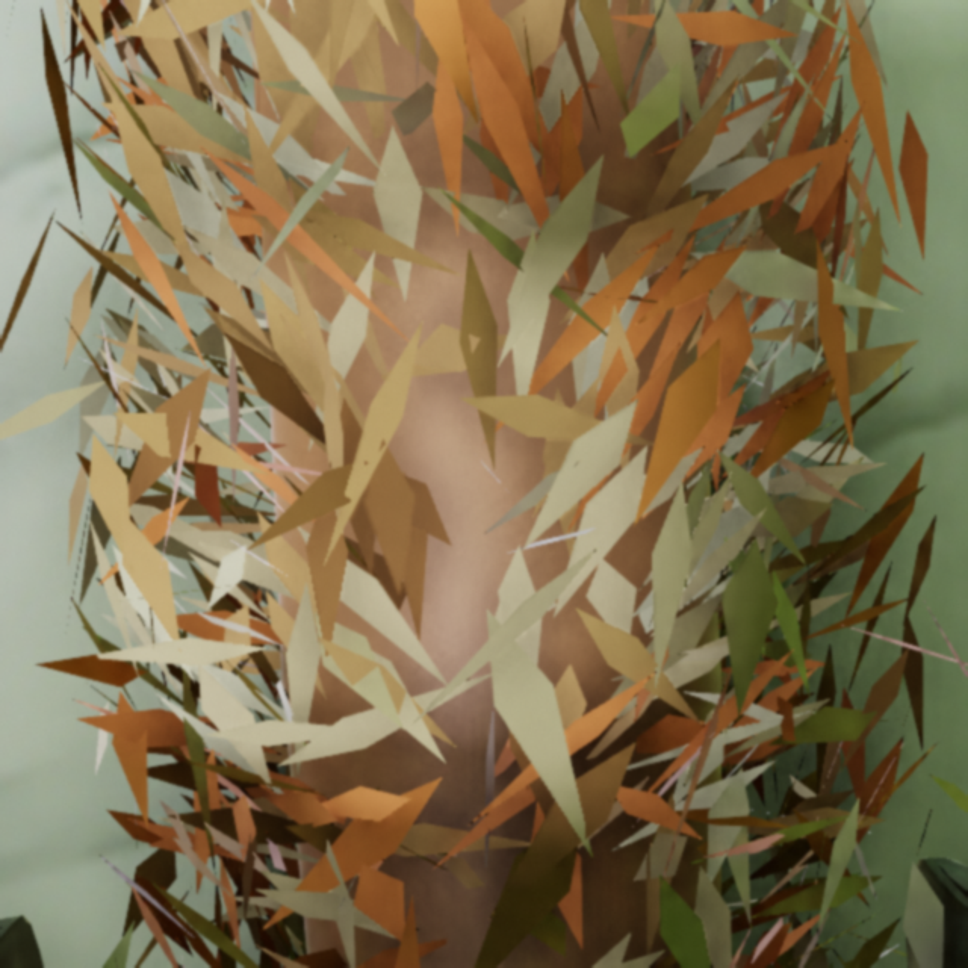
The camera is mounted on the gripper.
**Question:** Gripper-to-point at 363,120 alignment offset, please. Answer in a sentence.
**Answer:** Move the gripper 0.4 in to the left and 3.1 in up.

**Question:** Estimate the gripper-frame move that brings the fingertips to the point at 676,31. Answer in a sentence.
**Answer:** Move 0.7 in to the right, 3.3 in up and 0.5 in forward.

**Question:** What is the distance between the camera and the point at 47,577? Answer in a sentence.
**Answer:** It's roughly 5.4 in from the lens.

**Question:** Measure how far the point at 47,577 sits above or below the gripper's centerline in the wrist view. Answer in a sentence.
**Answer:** That's 0.7 in up, gripper frame.

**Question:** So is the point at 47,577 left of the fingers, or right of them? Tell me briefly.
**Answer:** Left, no doubt.

